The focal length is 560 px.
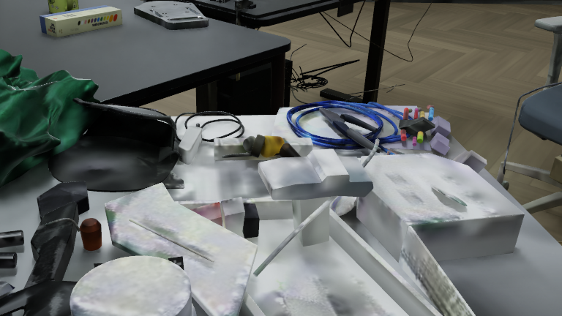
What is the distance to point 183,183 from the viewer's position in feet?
2.79

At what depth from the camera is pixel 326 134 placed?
103.1cm

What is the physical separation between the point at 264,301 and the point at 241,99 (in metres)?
1.59

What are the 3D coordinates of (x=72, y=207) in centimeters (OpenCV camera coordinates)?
(-27.3, 6.5, 73.2)

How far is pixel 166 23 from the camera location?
1546 mm

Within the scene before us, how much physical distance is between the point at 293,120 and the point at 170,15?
0.71 meters

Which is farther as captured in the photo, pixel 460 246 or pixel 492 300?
pixel 460 246

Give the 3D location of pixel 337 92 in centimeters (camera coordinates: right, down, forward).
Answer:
(32.7, -37.8, 321.7)

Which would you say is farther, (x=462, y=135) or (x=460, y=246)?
(x=462, y=135)

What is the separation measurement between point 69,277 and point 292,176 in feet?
0.94

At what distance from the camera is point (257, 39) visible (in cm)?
150.9

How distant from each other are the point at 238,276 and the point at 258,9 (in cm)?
128.5

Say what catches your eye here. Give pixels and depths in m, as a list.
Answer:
- pliers (338, 122): 1.037 m
- silver metal plate (187, 14): 1.635 m

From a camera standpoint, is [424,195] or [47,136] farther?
[47,136]

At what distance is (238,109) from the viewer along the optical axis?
2.16 metres

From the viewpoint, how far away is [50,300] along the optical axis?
56.1 centimetres

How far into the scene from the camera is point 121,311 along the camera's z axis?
1.491ft

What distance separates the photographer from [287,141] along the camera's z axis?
93.4 centimetres
